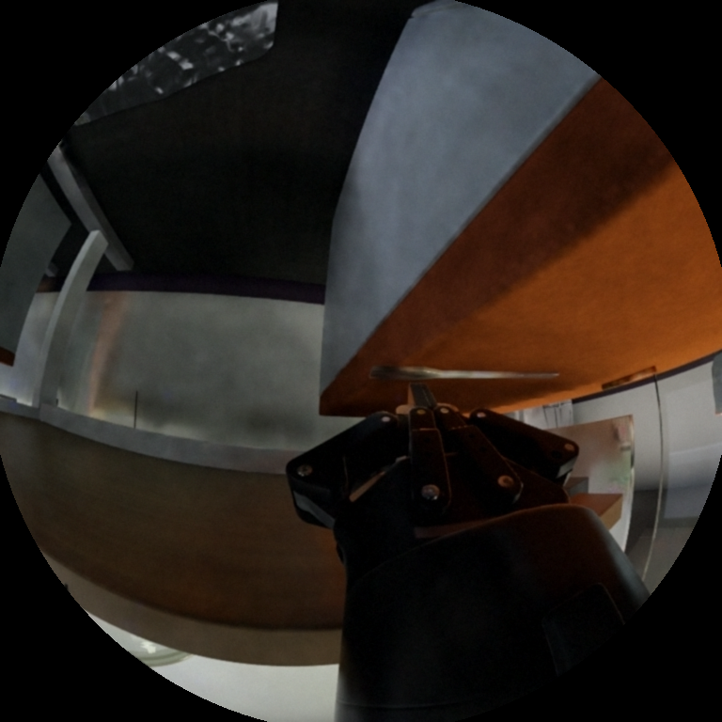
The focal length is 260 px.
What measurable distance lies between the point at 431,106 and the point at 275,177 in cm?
57.4

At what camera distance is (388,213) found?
179 millimetres

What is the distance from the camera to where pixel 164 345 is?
769mm

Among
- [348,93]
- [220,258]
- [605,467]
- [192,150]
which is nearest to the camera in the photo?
[605,467]

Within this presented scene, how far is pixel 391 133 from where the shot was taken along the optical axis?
18.5 cm

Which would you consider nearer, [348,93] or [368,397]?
[368,397]

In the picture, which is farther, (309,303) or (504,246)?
(309,303)

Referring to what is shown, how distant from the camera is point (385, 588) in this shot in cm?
3.4

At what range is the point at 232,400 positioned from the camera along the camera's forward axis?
2.626ft

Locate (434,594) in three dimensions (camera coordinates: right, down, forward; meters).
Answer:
(0.012, 0.037, 0.027)

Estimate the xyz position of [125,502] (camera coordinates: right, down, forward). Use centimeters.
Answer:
(-21.0, 12.6, 13.4)

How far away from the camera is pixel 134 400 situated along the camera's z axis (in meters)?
0.679

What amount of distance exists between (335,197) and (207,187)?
0.366 meters

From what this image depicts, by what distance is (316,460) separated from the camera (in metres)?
0.090

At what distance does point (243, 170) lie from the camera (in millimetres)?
477

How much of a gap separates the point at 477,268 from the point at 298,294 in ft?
3.166

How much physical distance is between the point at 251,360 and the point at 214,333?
0.601ft
